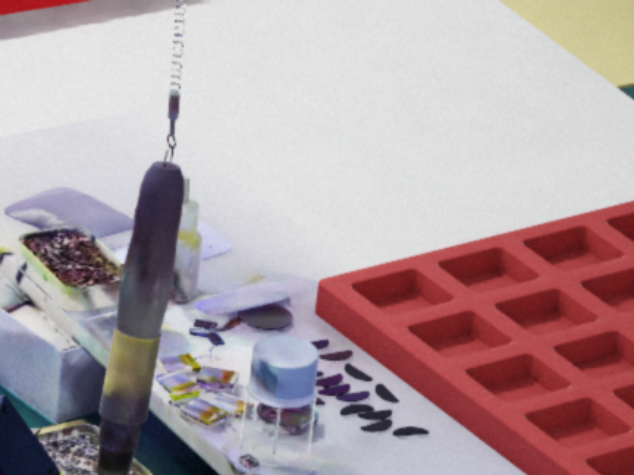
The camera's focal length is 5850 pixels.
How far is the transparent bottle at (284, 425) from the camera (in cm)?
434.6
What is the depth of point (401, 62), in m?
4.928
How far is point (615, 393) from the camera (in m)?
4.410
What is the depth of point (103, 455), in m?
4.353
